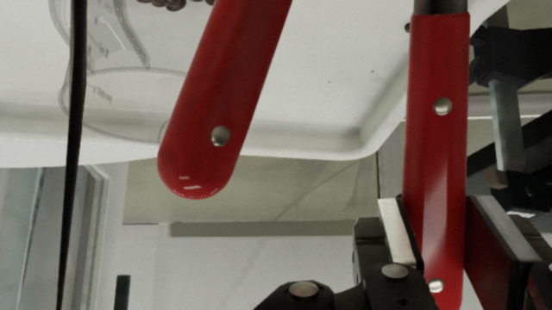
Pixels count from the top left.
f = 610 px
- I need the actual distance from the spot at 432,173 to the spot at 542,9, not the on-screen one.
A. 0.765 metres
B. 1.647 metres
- B.
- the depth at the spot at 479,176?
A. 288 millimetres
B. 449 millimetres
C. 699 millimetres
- B.
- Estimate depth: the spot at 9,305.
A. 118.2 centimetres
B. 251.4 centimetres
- A.
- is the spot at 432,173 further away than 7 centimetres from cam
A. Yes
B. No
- A.
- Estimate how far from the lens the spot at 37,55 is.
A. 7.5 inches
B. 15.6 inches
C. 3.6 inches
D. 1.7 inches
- B.
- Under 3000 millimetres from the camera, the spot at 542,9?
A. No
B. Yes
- B.
